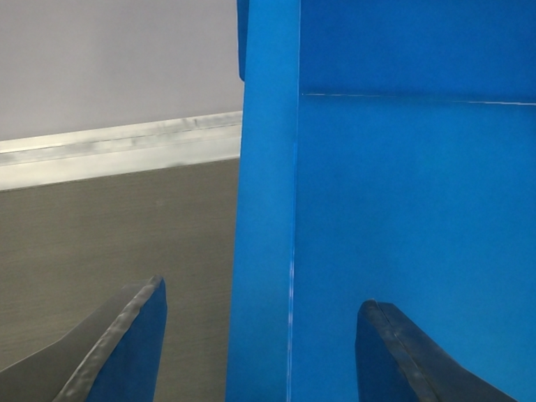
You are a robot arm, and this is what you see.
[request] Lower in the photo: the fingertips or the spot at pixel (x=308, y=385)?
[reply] the spot at pixel (x=308, y=385)
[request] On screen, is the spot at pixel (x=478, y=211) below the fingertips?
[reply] no
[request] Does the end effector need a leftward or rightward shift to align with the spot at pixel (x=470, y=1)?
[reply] right
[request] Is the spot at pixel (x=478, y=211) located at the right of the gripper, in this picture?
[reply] yes
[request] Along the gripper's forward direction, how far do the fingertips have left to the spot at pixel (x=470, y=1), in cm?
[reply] about 12.6 cm
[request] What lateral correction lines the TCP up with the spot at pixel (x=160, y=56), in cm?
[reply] left 6.3 cm
